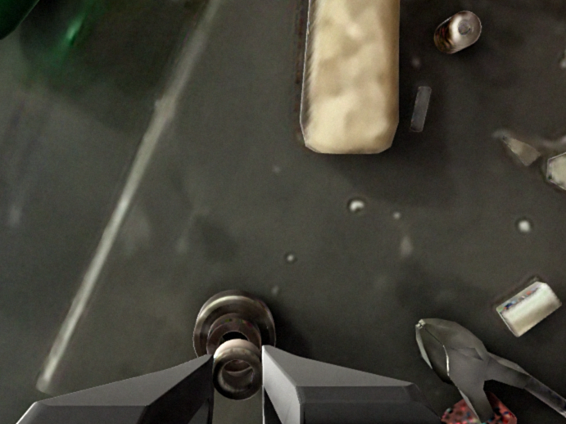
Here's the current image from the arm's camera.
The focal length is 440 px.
Question: My hand camera: how far up or down to the small metal cylinder from my aim? Tell me briefly.
Answer: About 0.109 metres up.

Question: How far forward must the end effector still travel before its fingertips come level with the dark metal bushing at 231,324? Tell me briefly.
Answer: 0.015 metres along the approach axis.

Question: Which way and how far, horizontally and vertically, to line the fingers up with the dark metal bushing at 231,324? Reply in plain English.
Answer: 0.003 metres to the left and 0.008 metres up in the tool frame.

